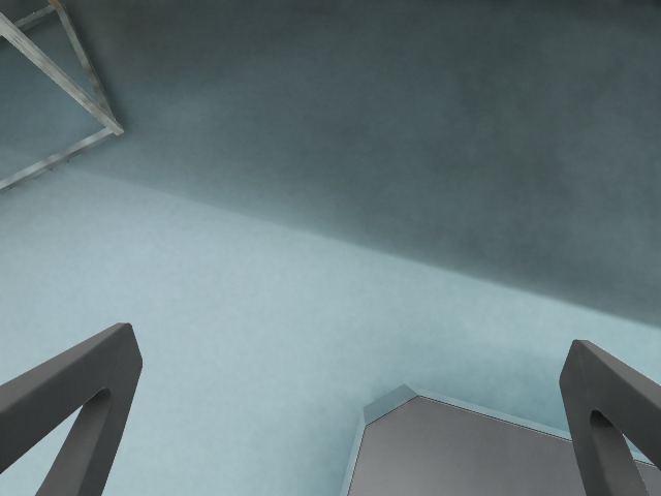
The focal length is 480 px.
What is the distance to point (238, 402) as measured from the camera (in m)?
0.928

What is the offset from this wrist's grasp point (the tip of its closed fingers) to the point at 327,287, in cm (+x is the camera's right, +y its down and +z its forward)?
(-0.9, 5.6, 85.2)

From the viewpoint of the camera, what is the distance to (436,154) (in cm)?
100.8

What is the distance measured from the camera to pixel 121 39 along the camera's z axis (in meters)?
1.103

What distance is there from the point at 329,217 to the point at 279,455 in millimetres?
473

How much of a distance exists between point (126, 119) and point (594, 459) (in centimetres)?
113.9

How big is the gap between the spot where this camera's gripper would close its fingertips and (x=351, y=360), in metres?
0.845

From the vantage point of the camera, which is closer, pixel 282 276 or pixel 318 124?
pixel 282 276

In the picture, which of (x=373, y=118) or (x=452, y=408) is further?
(x=373, y=118)

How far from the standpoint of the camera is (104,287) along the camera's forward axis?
987 mm

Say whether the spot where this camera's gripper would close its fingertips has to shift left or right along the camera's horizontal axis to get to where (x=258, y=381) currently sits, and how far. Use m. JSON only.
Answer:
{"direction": "left", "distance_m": 0.144}

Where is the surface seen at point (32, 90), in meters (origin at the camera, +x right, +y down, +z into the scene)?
(-0.678, -0.358, 1.088)

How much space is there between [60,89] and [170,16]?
0.302 meters

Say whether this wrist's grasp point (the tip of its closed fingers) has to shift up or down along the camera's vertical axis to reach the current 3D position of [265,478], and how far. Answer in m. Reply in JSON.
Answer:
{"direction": "down", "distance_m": 0.409}

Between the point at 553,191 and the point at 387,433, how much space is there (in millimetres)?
616

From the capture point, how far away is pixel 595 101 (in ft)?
3.325

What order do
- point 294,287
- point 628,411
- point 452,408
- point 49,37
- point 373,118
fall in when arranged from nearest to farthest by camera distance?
point 628,411 < point 452,408 < point 294,287 < point 373,118 < point 49,37

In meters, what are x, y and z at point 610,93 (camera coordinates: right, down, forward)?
(0.595, -0.328, 1.015)

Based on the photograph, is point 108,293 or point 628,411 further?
point 108,293

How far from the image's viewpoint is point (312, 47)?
107.4 cm

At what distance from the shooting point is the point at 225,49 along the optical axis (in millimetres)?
1084

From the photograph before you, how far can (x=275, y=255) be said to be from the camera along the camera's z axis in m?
0.982

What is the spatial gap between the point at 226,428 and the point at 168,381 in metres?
0.147

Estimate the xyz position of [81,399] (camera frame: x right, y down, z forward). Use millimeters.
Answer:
(-48, 29, 92)

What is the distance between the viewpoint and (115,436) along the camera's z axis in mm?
105

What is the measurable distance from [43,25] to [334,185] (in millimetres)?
792

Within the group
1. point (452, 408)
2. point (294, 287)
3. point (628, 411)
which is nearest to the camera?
point (628, 411)
